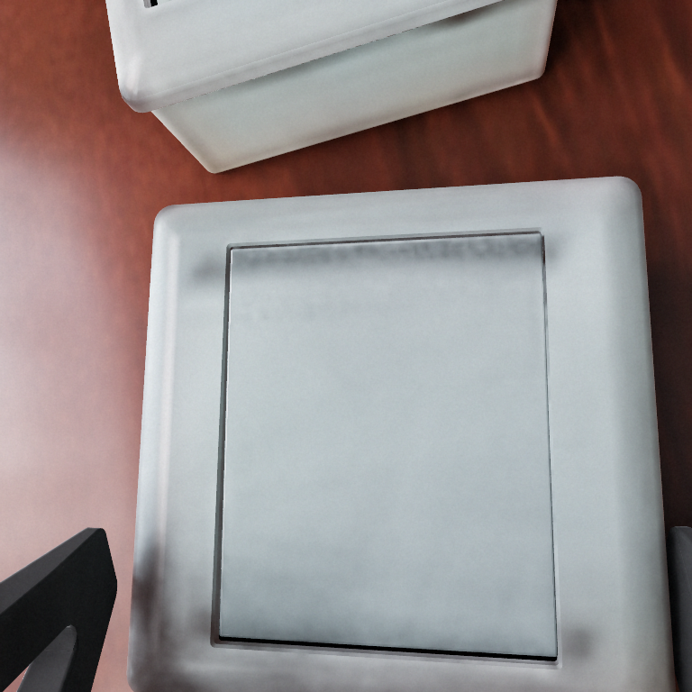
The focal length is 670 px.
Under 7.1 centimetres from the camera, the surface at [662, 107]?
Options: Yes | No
No
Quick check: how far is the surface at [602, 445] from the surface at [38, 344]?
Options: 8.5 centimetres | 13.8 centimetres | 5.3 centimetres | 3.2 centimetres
13.8 centimetres
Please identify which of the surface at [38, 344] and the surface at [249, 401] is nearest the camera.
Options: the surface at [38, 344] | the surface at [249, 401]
the surface at [249, 401]
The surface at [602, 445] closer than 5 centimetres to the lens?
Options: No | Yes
No
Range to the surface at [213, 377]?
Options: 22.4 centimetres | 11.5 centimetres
11.5 centimetres
